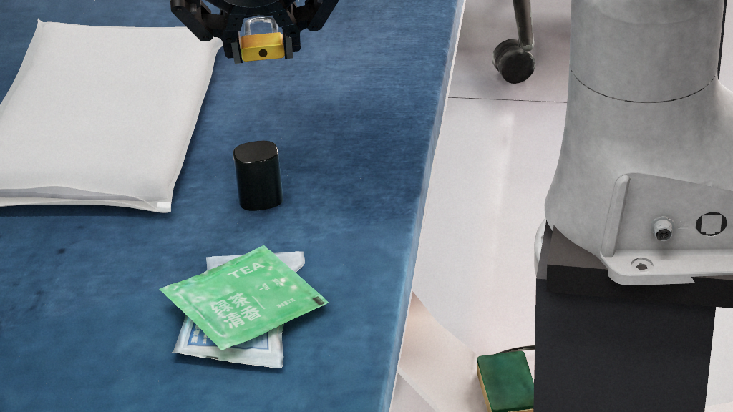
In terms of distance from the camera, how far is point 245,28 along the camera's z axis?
137.9 cm

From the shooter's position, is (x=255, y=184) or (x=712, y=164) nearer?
(x=712, y=164)

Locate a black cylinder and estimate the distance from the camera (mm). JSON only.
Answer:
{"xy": [251, 186], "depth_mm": 1334}

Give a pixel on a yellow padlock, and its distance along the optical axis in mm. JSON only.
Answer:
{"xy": [266, 51], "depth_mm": 1317}

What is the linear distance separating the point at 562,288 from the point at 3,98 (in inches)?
22.91

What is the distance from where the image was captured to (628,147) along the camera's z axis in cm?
118.9

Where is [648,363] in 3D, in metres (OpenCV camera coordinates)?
(0.228, 0.127, 1.297)

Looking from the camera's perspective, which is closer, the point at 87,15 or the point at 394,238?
the point at 394,238

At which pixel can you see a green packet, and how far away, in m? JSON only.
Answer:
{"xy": [212, 300], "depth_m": 1.225}

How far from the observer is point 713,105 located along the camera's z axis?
3.915 ft

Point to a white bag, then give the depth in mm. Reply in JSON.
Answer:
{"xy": [83, 131], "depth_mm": 1403}

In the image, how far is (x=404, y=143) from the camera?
4.654ft

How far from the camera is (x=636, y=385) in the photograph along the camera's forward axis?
1.313 metres

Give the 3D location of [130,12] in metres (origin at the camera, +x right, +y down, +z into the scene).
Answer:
(-0.238, -0.196, 1.625)

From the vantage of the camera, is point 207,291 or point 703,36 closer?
point 703,36

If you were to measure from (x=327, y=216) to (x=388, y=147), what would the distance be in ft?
0.357

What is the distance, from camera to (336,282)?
127.1 cm

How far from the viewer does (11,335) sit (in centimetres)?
123.9

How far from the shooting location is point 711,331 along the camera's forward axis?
4.146 ft

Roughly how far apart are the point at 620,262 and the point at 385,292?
0.183 m

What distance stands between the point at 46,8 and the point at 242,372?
0.599 metres
